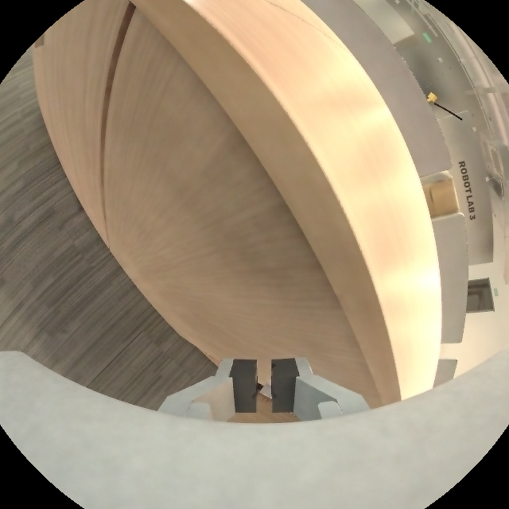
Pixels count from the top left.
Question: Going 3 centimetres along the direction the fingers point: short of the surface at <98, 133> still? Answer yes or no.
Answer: Yes.

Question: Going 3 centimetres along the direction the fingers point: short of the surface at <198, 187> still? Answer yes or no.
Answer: No.

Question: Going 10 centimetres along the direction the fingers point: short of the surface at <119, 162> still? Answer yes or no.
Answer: No.

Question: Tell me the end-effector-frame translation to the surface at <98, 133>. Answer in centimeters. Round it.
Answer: left 15, up 16, forward 5

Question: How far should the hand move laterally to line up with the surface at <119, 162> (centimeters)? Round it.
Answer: left 12

